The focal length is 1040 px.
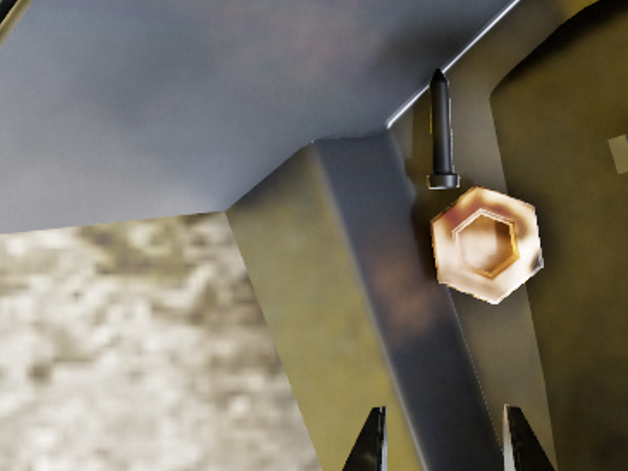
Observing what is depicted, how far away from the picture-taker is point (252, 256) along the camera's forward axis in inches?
8.97

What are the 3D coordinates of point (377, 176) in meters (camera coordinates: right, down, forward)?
(0.014, -0.013, 0.230)

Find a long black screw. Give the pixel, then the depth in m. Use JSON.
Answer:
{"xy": [439, 176], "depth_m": 0.228}

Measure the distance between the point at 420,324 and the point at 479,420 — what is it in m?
0.027

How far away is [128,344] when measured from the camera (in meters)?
0.249

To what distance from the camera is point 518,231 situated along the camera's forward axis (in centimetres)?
22.7

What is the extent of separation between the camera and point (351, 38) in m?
0.194

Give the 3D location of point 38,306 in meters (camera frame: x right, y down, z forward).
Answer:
(-0.062, 0.016, 0.246)

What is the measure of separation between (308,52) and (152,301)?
8.5cm

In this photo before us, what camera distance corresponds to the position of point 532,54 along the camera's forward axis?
9.12 inches

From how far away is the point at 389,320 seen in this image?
21.9 cm

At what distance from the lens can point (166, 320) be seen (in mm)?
249

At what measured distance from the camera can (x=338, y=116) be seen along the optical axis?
21.7 centimetres

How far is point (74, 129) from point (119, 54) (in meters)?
0.015
